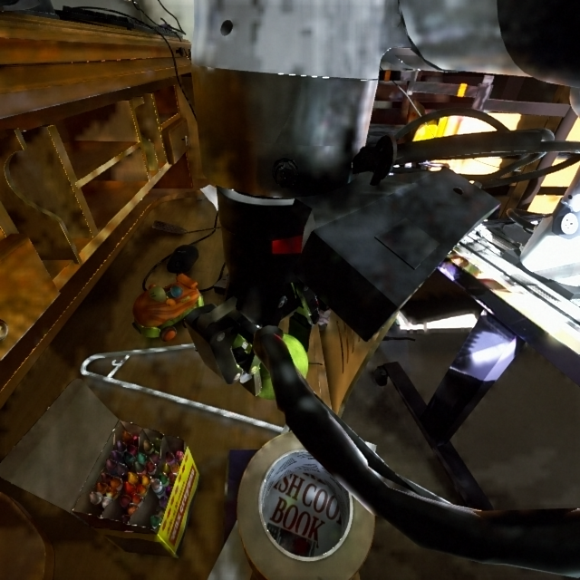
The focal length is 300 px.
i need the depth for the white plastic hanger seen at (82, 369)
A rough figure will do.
18 inches.
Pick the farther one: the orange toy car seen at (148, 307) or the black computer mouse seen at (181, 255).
The black computer mouse.
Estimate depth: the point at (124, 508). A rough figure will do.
10 inches.
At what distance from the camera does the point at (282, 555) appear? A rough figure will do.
9 inches.
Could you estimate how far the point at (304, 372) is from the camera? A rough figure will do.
10 inches.
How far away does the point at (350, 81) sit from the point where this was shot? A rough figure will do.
5 inches.
